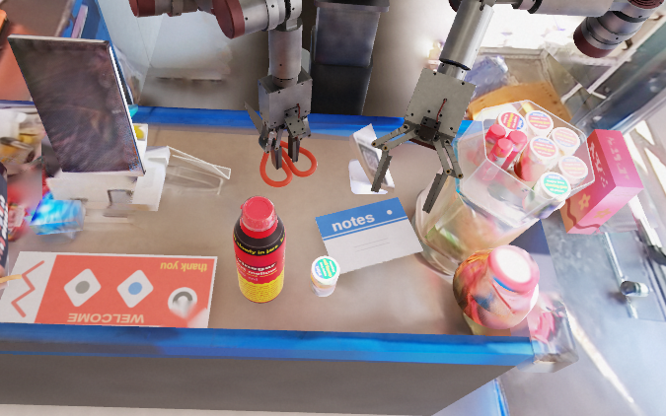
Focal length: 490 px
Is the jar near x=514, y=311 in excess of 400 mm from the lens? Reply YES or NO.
YES
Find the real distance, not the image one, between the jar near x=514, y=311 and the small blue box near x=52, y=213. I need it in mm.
877 mm
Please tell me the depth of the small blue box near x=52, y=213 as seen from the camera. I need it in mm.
929 mm
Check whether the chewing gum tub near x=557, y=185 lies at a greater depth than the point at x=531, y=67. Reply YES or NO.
NO
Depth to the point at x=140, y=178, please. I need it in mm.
1007 mm
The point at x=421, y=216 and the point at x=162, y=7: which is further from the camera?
The point at x=421, y=216
